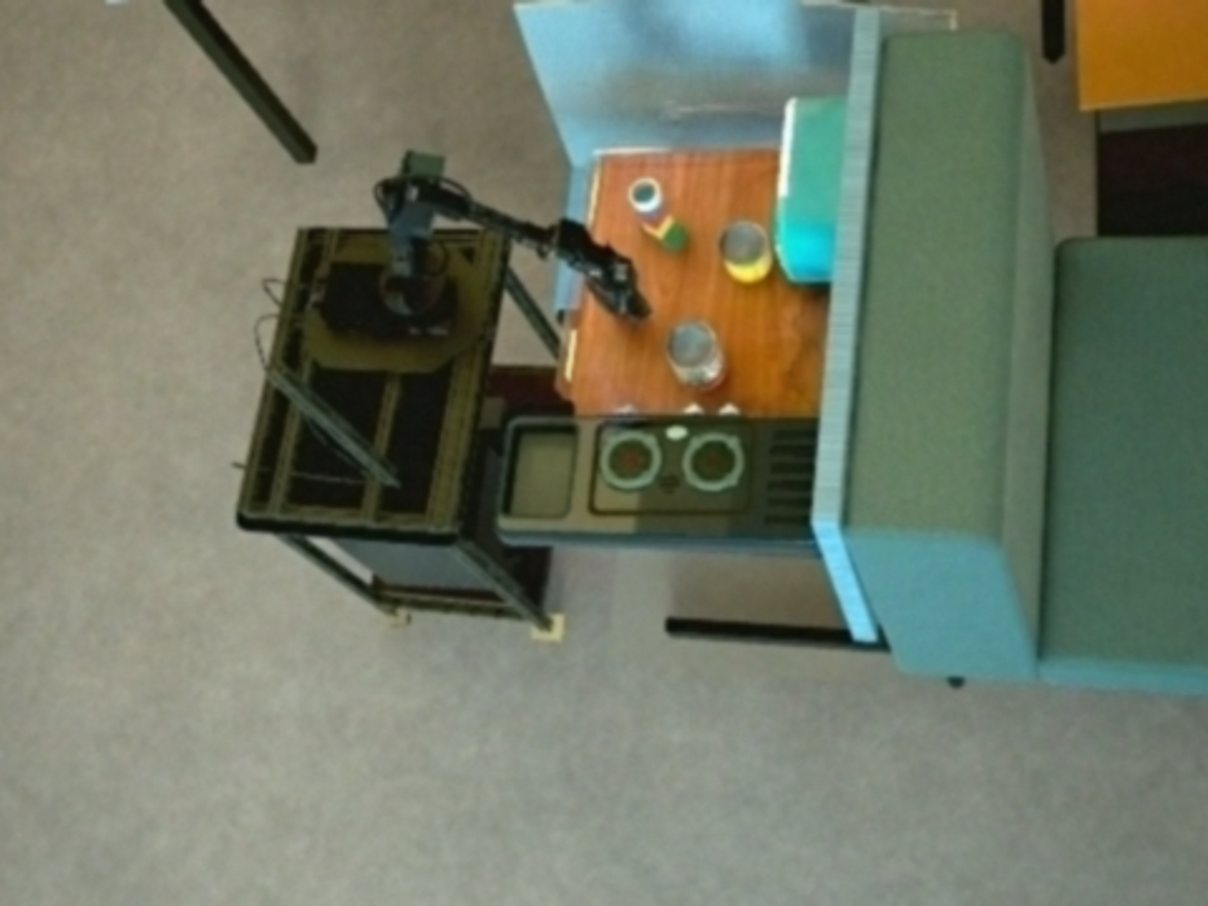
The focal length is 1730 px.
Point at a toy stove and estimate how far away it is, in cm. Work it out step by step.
Position in the image: (665, 484)
Opposite edges: (657, 548), (662, 415)
Apparent size = sqrt((662 - 657)**2 + (548 - 415)**2) = 133 px
Actual size ~ 18.2 cm
Distance = focal length * actual size / apparent size = 1730 * 18.2 / 133 = 236.7 cm
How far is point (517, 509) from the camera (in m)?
2.399
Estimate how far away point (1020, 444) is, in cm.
210.1
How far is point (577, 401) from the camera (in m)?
2.434
